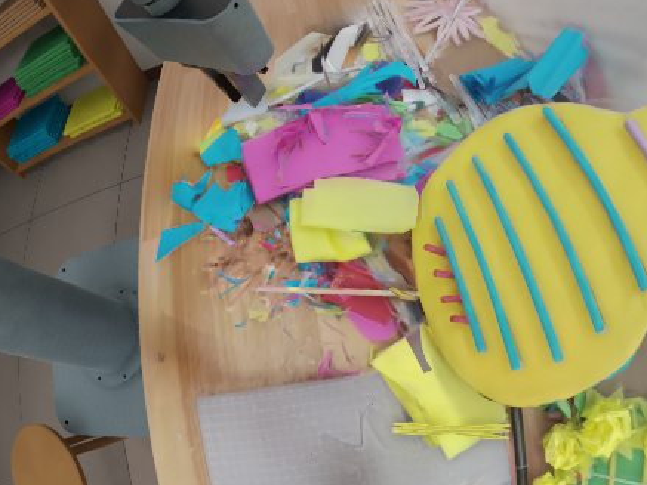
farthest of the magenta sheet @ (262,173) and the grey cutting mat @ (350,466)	the magenta sheet
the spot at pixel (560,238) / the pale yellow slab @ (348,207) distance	193 millimeters
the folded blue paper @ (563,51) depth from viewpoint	311 millimeters
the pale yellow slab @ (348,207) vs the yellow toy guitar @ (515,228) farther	the pale yellow slab
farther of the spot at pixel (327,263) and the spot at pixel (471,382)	the spot at pixel (327,263)
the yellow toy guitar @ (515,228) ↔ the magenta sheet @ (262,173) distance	260 millimeters
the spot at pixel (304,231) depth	348 millimeters
